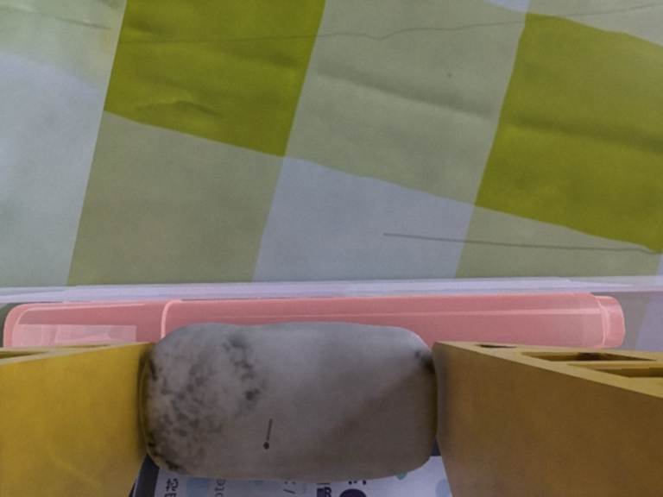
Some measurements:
**Question:** Looking at this photo, what's the depth of the white eraser seen at (301, 402)?
**Answer:** about 0.065 metres

**Question:** Looking at this photo, is the spot at (408, 221) farther from the camera than the spot at (160, 358)?
**Answer:** yes

**Question:** How far away does the spot at (116, 363) sit from the point where this was shot?
**Answer:** about 0.061 metres

**Question:** The spot at (228, 277) is how far from the white eraser seen at (301, 402)?
**Answer:** about 0.058 metres

**Question:** What's the range from the camera to the spot at (421, 249)?
**Answer:** about 0.115 metres

